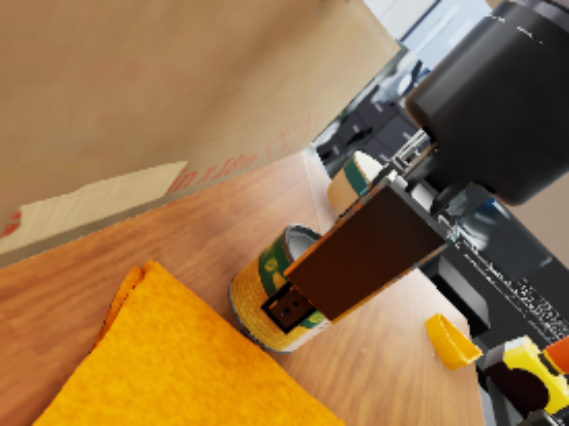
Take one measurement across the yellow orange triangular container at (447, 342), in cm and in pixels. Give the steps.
Physical size ~ 5.9 cm
Edge pixels: (426, 321), (468, 363)
Apparent size = sqrt((468 - 426)**2 + (363 - 321)**2) = 59 px
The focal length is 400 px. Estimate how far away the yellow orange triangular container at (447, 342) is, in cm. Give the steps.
Distance from the camera = focal length * physical size / apparent size = 400 * 5.9 / 59 = 40.0 cm
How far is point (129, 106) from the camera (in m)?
0.17
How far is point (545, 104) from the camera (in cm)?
14.6
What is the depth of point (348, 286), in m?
0.17
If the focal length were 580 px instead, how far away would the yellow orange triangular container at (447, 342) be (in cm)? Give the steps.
Distance from the camera = focal length * physical size / apparent size = 580 * 5.9 / 59 = 58.0 cm
